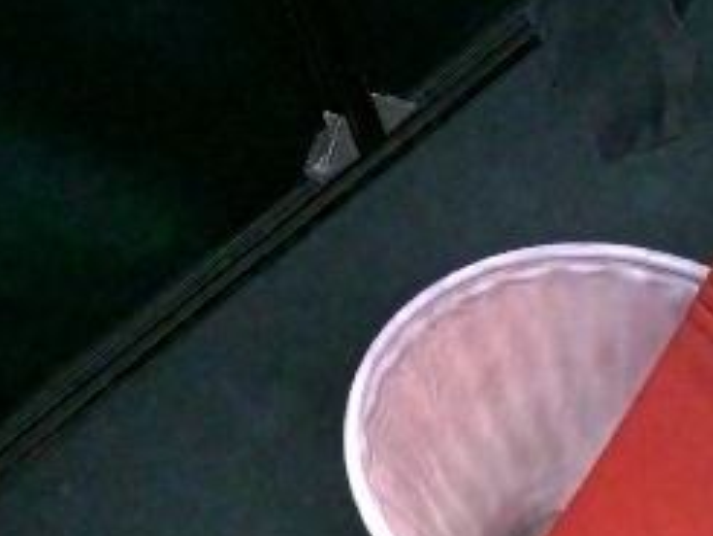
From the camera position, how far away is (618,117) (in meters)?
0.129

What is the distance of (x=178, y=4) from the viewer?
317 mm

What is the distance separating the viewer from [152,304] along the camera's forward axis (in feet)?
1.252

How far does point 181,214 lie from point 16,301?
0.099m

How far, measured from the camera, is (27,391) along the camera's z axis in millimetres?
350

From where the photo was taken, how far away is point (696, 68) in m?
0.400

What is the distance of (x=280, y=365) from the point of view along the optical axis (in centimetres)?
33.9

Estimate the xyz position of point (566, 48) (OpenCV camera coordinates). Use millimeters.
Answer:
(37, -41, 132)

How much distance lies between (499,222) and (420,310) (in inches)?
7.35

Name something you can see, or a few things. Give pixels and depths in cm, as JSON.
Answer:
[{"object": "red knife", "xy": [667, 455], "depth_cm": 17.6}]

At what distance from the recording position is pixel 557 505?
0.822 feet

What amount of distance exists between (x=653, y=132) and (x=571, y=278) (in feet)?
0.240

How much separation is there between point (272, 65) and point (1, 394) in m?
0.232

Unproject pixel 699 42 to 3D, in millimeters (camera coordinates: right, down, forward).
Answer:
(187, -129, 416)

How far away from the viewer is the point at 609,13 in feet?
0.400
